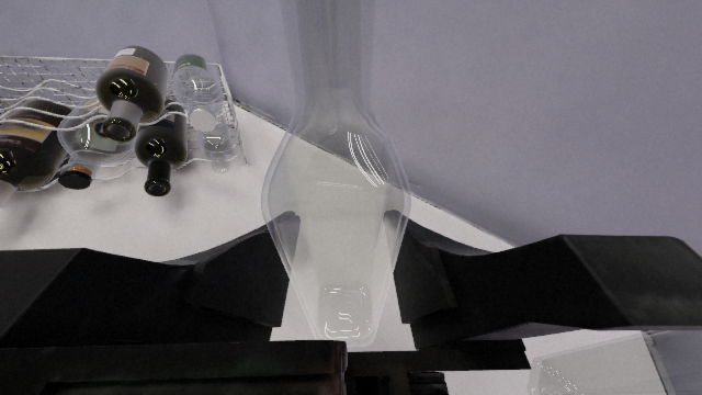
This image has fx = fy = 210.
### How long would a straight line from the white wine rack at (26, 99) to the clear unlabeled bottle at (332, 148) be? Don't use digits.
fifty-nine centimetres

### Estimate how far from the lens the clear unlabeled bottle at (332, 148) is. Don't use digits.
seven centimetres

### how far apart the point at (236, 250) and the dark wine bottle at (136, 79)
Don't use digits.
forty-two centimetres

### Work out how far the dark wine bottle at (136, 79) is from the camera's viewpoint. Don't use digits.
thirty-one centimetres

### Please tell me the depth of the white wine rack at (26, 99) as seen from the camera. Don't use digits.
thirty-two centimetres

### 5 centimetres: is the point at (236, 250) farther than that from the camera? (yes/no)
yes

### Does the point at (486, 236) fall at a range of less than 100 centimetres from the camera? (yes/no)
yes

